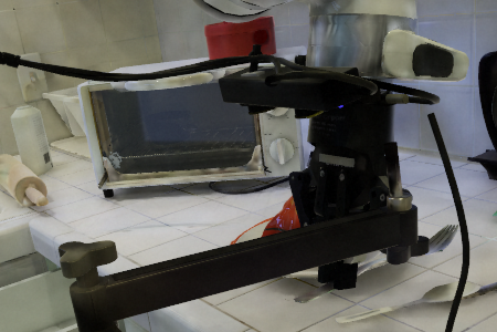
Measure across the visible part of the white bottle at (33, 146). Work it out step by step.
True size ~ 14.7 cm
Edges: (23, 106), (40, 174)
Size in pixels = sqrt((40 - 23)**2 + (174 - 106)**2) = 70 px
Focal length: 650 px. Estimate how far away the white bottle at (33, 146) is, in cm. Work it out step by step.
Distance = focal length * true size / size in pixels = 650 * 14.7 / 70 = 136.5 cm
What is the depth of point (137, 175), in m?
1.12
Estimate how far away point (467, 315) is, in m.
0.62
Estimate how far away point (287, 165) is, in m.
1.07
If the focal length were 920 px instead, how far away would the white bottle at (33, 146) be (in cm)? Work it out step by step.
Distance = focal length * true size / size in pixels = 920 * 14.7 / 70 = 193.2 cm
